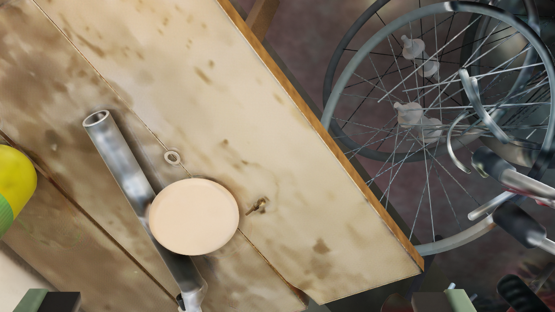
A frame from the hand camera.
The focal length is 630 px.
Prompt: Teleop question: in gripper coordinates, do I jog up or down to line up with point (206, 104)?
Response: Down.

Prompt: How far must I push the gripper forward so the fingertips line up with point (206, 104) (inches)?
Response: 15.8 inches.

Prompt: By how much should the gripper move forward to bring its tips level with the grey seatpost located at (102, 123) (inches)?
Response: 15.8 inches.

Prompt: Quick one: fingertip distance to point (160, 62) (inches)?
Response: 16.3 inches.

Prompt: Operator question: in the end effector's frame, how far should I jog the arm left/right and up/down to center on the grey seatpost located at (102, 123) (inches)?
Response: Left: 6.0 inches, down: 4.6 inches.

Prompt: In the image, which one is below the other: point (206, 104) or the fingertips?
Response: The fingertips.

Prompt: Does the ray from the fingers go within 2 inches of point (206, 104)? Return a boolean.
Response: False

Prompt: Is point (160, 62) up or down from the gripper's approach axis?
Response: Down.

